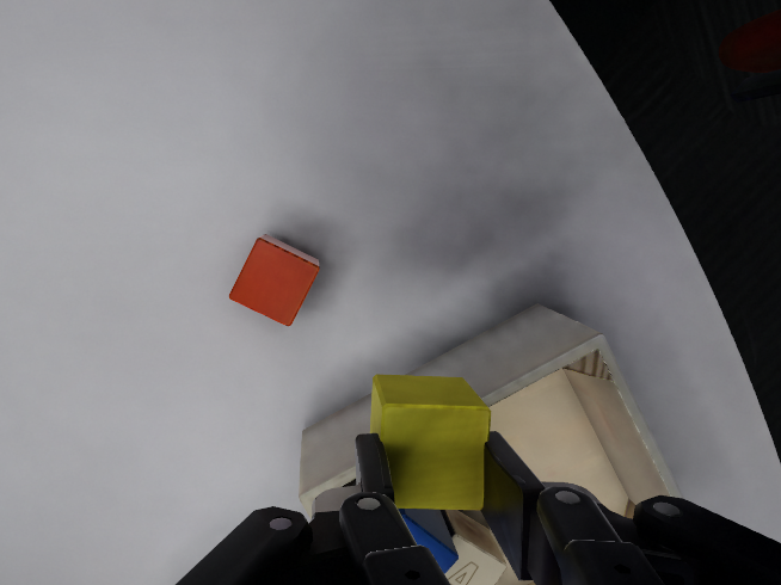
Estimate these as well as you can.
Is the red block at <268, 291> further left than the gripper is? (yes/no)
Yes.

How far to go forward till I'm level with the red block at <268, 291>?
Around 0.078 m to go.

